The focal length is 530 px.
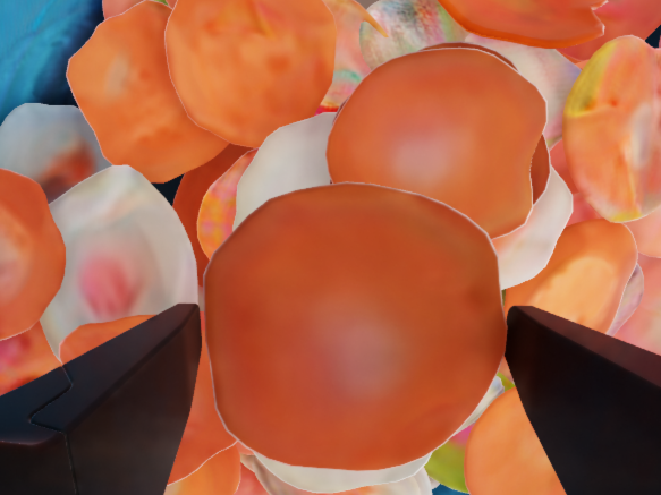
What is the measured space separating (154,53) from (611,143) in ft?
0.52

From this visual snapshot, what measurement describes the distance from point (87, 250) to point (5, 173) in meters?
0.04

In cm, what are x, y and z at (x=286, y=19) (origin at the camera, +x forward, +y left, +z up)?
(16.8, 1.4, 7.2)

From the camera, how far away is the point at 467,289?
105mm

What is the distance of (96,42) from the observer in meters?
0.18

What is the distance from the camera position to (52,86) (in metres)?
0.23

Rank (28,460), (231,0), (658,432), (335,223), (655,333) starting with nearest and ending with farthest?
1. (28,460)
2. (658,432)
3. (335,223)
4. (231,0)
5. (655,333)

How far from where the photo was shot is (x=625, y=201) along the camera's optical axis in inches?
7.13

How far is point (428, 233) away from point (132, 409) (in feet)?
0.20

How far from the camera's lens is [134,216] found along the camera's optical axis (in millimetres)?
170

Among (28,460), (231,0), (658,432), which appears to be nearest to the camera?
(28,460)

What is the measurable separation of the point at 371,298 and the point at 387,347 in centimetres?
1.1

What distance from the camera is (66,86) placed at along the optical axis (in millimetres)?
235

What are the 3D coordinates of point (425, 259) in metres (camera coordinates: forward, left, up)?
(0.103, -0.018, -0.002)

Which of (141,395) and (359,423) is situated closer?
(141,395)

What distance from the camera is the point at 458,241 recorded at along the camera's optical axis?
0.10 m

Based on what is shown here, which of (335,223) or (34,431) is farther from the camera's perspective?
(335,223)

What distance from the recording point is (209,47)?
0.585 ft

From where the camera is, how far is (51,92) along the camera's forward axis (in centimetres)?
23.2

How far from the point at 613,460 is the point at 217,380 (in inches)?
2.77

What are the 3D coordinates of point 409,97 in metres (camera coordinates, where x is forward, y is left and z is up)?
(0.152, -0.022, 0.042)

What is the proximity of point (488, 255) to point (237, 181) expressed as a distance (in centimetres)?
9.6

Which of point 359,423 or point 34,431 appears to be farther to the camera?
point 359,423
